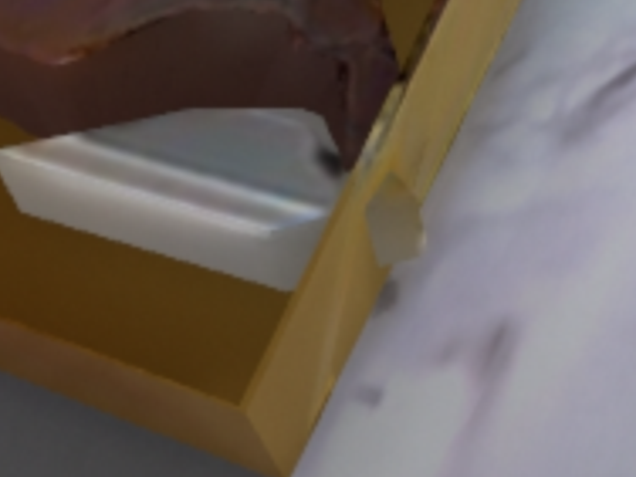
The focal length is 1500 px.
(1) What's the z-distance of the point at (62, 353) from the camera in centimetres?
Solution: 41.5 cm
(2) If I'm looking through this camera, how far away is the point at (248, 150) in centimetres?
Solution: 45.3 cm
(3) What is the distance between the point at (265, 279) and the point at (461, 1), measured point to point in centimetres?
Solution: 10.6 cm
(4) Give the depth of the point at (465, 52) relative to the camera. Report lengths in centimetres.
Solution: 48.0 cm
(5) Tell me the distance from the viewpoint to the point at (461, 1). Report lengths in centimetres.
Solution: 46.7 cm
(6) how far is it the point at (62, 353) to the point at (465, 52)
Report lengths in centimetres.
Solution: 16.3 cm
(7) What's the as-the-crow-flies distance from the point at (164, 69) to the point at (248, 150) in centimetres?
Solution: 4.3 cm
